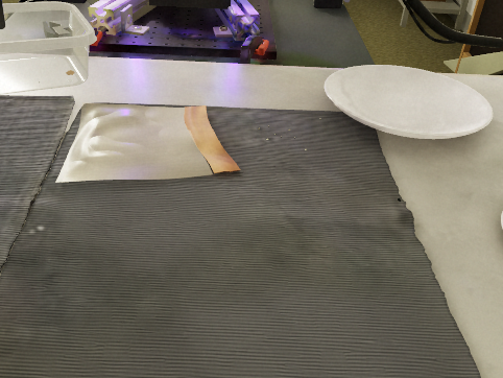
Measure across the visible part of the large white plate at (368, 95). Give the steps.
Actual span ≈ 19.2 cm
Edge pixels: (324, 88), (492, 116)
Span in pixels = √((492 − 324)² + (116 − 88)²) = 170 px
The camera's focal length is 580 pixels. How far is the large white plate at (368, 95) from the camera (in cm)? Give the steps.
Depth = focal length × actual span / span in pixels = 580 × 19.2 / 170 = 65.5 cm
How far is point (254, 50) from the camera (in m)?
0.857
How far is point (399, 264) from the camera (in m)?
0.470
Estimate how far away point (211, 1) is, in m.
0.921
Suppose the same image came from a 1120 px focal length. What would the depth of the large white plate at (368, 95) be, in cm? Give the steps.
Depth = focal length × actual span / span in pixels = 1120 × 19.2 / 170 = 126.5 cm
